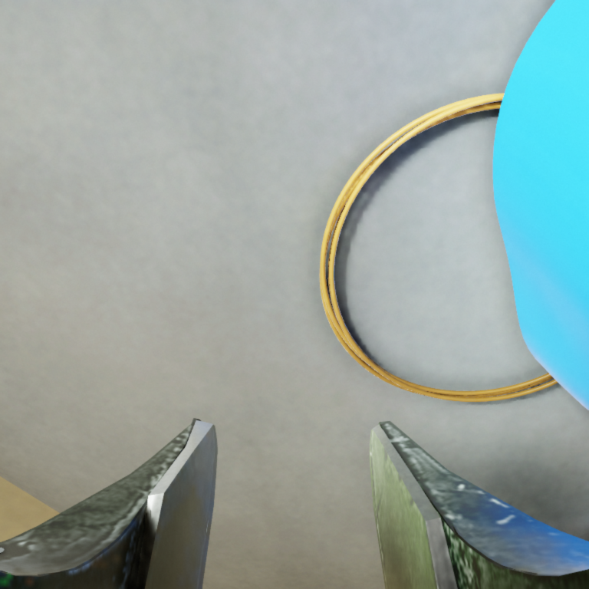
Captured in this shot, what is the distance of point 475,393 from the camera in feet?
0.810

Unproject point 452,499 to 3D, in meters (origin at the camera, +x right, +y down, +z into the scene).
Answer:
(0.023, 0.030, 0.091)

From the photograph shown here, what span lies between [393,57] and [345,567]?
24.7 cm

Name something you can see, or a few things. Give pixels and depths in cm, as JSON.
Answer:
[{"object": "coiled strands", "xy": [449, 113], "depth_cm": 19.0}]

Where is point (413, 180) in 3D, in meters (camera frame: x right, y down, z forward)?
(0.041, -0.039, 0.209)

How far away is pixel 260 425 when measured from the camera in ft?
0.862

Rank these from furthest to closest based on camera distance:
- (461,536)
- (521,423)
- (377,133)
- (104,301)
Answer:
(521,423) > (104,301) > (377,133) > (461,536)

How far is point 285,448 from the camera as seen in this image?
269 millimetres

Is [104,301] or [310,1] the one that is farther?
[104,301]

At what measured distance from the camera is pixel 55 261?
225 mm

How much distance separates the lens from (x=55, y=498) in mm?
308

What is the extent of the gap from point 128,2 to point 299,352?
13.6 centimetres

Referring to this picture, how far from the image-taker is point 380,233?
21.8 cm

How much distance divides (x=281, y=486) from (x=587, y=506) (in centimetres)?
14.7

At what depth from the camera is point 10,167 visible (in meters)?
0.205

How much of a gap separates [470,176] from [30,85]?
146 mm

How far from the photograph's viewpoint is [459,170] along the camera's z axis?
0.679 feet

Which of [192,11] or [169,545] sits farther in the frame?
[192,11]
